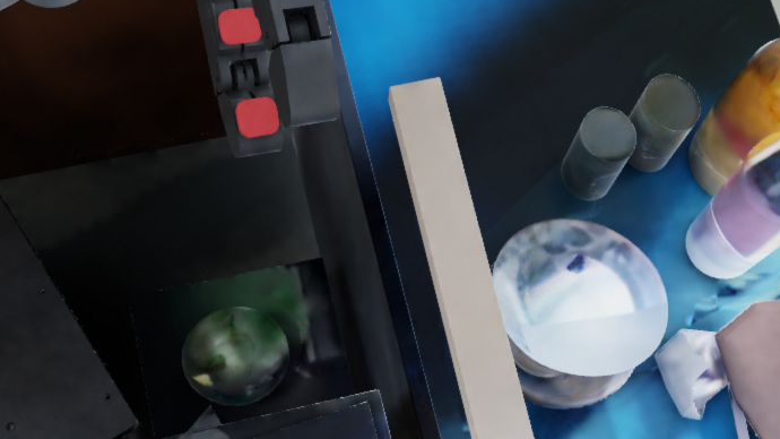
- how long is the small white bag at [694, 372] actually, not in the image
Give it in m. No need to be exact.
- 0.1 metres
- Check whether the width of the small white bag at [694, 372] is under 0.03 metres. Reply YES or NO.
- NO
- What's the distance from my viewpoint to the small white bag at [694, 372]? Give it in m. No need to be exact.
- 1.5 metres
